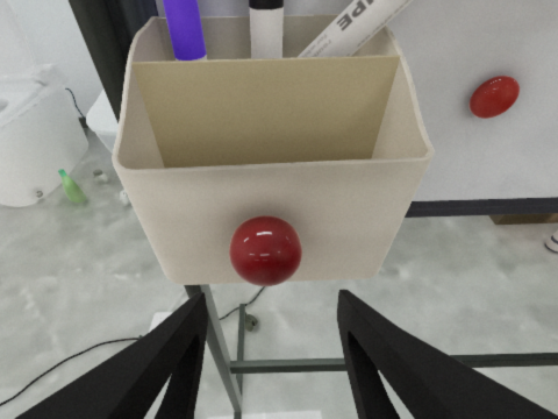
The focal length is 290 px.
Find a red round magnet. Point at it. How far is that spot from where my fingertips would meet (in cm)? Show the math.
Where the fingertips would meet: pixel (271, 303), depth ≈ 11.3 cm
Red round magnet: pixel (279, 250), depth ≈ 11.0 cm
Ahead = object depth - fingertip depth = 11.0 - 11.3 = -0.3 cm
Right of the fingertips ≈ 0.3 cm
Down from the fingertips ≈ -2.1 cm
Total distance = √(ahead² + right² + down²) = √((-0.3)² + 0.3² + (-2.1)²) = 2.1 cm
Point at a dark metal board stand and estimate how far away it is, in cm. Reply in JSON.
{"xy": [248, 324], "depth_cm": 99.8}
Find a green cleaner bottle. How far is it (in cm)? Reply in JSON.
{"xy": [66, 182], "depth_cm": 144.7}
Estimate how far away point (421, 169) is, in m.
0.11
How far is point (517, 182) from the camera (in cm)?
24.9
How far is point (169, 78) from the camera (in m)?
0.13
